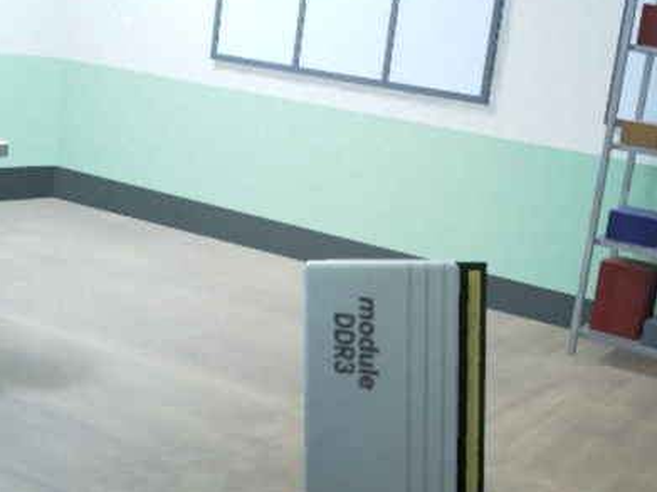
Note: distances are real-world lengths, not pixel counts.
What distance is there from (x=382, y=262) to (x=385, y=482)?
0.038 metres

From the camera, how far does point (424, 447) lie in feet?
0.558

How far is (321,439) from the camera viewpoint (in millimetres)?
171

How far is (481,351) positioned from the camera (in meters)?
0.170

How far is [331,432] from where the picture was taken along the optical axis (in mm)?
170

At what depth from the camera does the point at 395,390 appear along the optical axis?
0.169 meters

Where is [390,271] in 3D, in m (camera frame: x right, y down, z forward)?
(0.010, 0.004, 0.167)

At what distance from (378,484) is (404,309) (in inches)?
1.20

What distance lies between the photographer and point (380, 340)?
168mm

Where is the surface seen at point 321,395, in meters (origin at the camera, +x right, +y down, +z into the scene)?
(-0.001, 0.025, 0.170)

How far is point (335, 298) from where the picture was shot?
167 mm

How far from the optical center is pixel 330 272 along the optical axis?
16.7 cm

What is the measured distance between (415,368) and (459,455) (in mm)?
18
